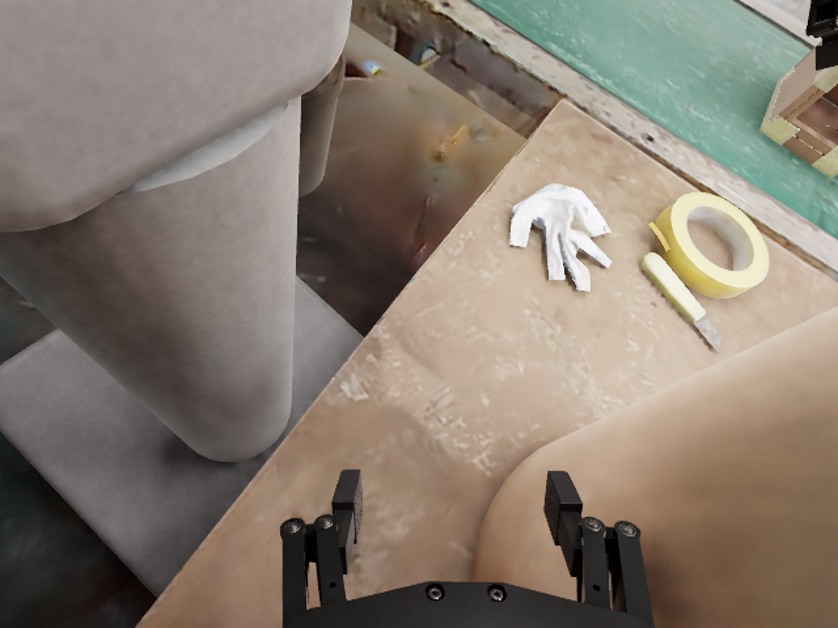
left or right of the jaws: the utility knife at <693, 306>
right
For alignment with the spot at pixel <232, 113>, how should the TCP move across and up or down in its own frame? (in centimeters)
left 8.1, up 13.2
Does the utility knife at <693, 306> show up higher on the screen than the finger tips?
yes
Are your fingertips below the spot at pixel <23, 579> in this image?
no
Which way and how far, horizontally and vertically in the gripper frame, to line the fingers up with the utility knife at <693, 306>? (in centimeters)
right 23.7, down 1.8
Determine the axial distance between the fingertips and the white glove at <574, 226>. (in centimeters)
29.6
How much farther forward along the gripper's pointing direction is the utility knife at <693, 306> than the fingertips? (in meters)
0.276
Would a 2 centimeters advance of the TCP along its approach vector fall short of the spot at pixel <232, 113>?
yes
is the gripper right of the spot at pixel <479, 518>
no
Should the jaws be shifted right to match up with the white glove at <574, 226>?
yes
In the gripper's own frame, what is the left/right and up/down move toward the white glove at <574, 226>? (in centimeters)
right 12.5, up 5.3
